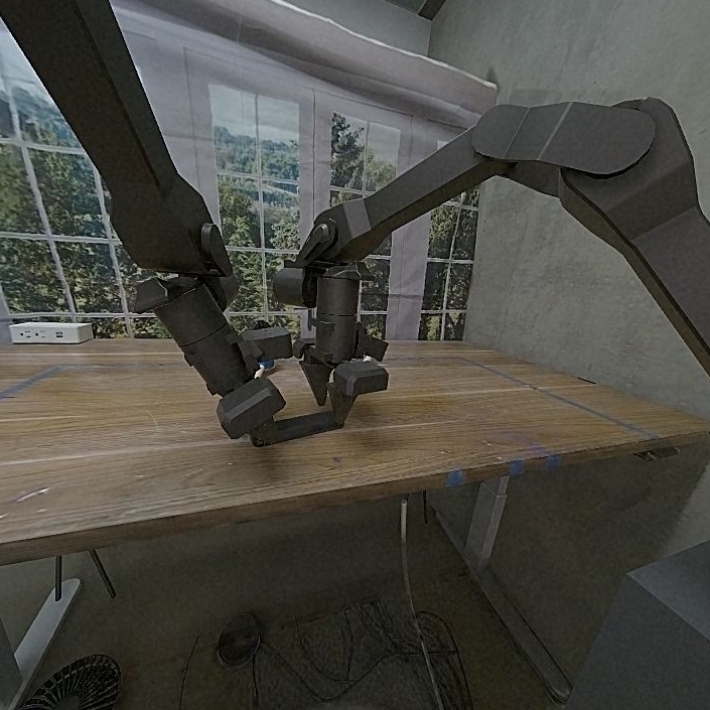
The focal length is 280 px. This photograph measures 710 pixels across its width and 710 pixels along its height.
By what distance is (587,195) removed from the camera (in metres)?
0.207

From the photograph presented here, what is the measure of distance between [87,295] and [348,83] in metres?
0.979

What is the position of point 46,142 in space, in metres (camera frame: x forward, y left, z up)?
(0.633, 0.736, 0.502)

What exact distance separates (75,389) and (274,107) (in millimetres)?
857

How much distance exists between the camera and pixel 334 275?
0.348 metres

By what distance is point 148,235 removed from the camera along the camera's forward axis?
222mm

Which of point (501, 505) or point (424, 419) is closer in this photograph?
point (424, 419)

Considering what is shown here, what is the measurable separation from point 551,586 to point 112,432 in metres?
1.224

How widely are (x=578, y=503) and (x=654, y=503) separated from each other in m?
0.174

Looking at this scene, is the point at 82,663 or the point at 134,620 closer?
the point at 82,663

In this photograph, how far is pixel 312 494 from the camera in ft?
0.960

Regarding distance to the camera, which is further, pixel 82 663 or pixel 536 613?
pixel 536 613

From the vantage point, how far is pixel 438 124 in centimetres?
98.0

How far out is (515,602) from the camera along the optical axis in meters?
0.990

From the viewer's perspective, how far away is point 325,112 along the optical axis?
831mm

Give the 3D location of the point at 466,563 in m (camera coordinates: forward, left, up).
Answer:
(1.141, -0.445, -0.851)

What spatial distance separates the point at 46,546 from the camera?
0.713 ft
